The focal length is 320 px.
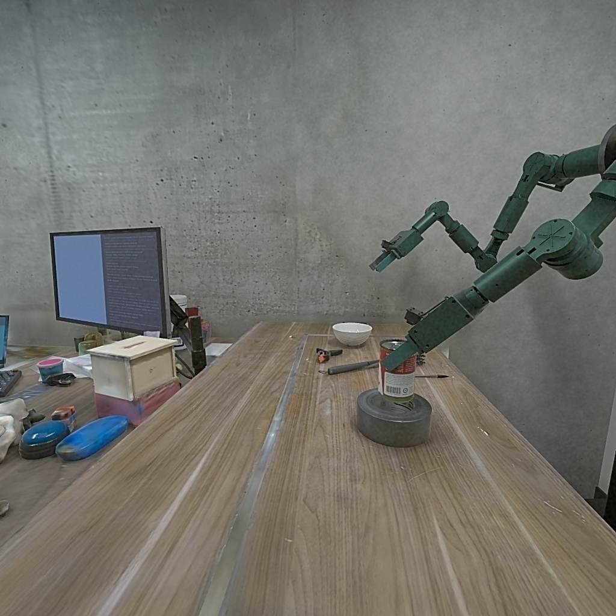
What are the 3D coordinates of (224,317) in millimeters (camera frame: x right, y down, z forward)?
(-414, 49, 1581)

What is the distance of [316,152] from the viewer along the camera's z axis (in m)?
1.40

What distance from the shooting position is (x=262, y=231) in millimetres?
1486

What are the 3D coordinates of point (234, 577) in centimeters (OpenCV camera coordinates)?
(-7.8, 28.6, 34.0)

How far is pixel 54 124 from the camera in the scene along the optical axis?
4.940 ft

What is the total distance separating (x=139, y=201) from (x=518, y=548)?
1.75 metres

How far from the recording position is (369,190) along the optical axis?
1.40m

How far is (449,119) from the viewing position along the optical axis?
132.1 centimetres

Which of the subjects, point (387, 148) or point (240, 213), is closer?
point (387, 148)

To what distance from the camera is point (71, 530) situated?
397 millimetres

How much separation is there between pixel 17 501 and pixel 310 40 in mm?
1715

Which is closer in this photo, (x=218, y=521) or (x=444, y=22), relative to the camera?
(x=218, y=521)

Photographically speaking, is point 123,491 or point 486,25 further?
point 486,25

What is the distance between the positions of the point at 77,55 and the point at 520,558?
7.191 feet

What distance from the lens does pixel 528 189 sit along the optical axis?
1070 mm

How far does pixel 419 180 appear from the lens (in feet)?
4.51

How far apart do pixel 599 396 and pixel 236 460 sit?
1.71 metres

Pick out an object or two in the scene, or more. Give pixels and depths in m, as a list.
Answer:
- wooden box [140, 355]: 0.764 m
- blue buzzer [50, 432]: 0.682 m
- duct tape roll [412, 432]: 0.556 m
- white bowl [349, 337]: 1.094 m
- teal tub [53, 369]: 1.051 m
- blue case [91, 437]: 0.692 m
